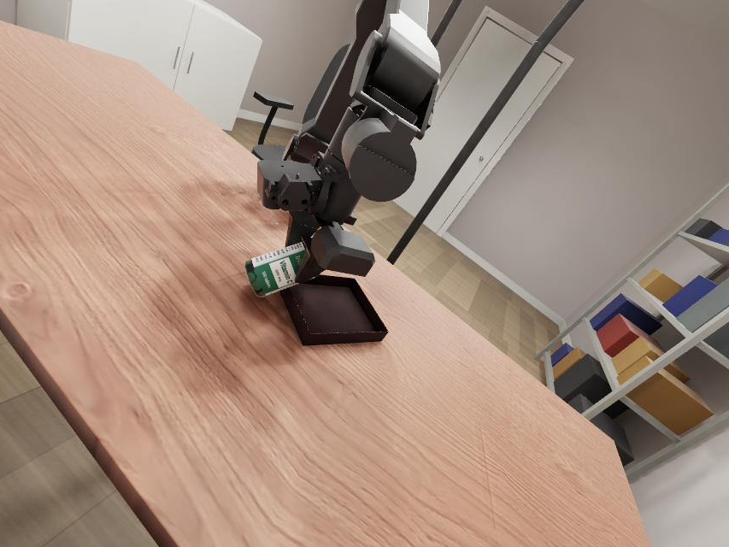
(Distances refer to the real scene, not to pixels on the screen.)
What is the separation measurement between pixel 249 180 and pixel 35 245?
39.3cm

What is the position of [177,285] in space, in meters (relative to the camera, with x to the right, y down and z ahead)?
(-0.206, 0.013, 0.379)

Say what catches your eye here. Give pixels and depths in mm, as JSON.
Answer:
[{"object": "pill bottle", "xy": [289, 258], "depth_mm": 407}, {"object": "black box", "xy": [320, 305], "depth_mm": 479}]

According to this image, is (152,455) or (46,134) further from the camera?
(46,134)

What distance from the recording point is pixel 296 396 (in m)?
0.344

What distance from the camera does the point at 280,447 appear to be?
0.295 metres

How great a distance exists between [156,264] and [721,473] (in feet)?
6.732

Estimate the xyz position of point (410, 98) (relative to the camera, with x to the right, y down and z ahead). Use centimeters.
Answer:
(4.5, -16.6, 31.3)

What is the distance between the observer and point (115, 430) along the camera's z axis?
248mm

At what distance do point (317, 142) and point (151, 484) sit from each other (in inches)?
20.40

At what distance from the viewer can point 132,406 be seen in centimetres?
26.5

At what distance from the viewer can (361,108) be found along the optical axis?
0.330 metres

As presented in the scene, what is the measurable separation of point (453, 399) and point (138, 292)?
407 millimetres

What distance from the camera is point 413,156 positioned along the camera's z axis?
0.270 metres

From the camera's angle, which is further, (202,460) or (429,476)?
(429,476)

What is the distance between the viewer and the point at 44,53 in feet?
2.148

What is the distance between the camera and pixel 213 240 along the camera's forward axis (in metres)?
0.473

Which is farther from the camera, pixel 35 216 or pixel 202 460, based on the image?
pixel 35 216
